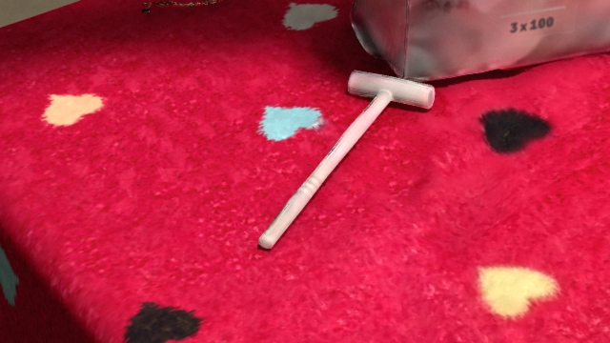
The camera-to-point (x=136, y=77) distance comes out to 69.0 cm.
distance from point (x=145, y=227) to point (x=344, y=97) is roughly 12.8 cm
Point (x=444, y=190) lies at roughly 60.2 cm from the camera.
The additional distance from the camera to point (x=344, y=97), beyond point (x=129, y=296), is 11.1 cm.
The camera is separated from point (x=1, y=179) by 62.3 cm.
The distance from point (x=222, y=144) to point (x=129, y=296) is 11.0 cm.
